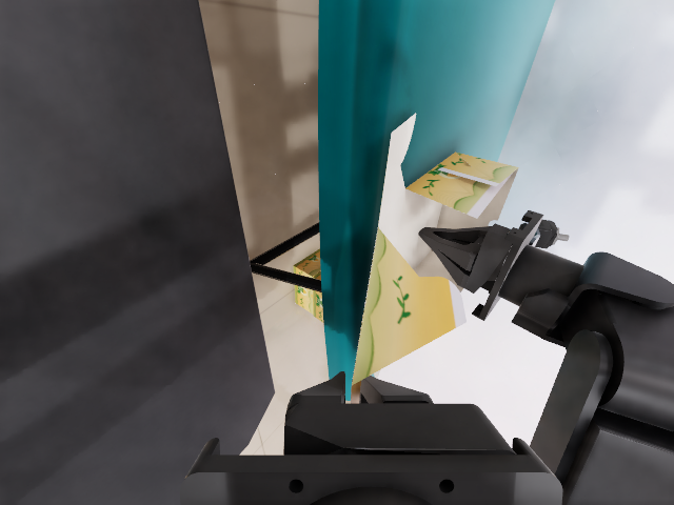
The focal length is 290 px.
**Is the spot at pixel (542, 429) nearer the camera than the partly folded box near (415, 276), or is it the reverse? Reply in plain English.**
The nearer one is the partly folded box near (415, 276).

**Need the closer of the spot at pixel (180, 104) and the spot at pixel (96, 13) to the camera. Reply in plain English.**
The spot at pixel (96, 13), by the look of it.

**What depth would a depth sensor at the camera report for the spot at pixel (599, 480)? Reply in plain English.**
Roughly 188 mm.

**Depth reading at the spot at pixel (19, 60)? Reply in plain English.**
I'd say 129 mm.

